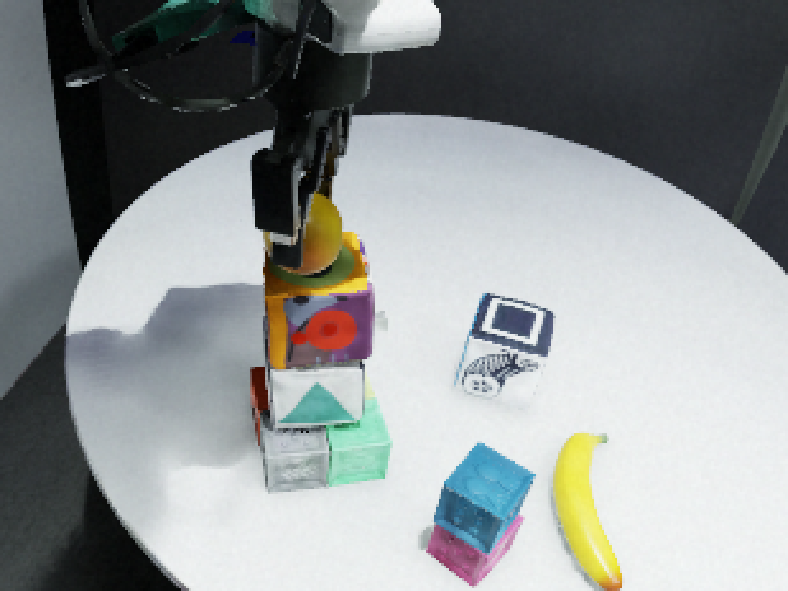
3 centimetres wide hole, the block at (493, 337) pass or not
nope

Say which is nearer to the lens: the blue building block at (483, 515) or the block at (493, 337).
blue building block

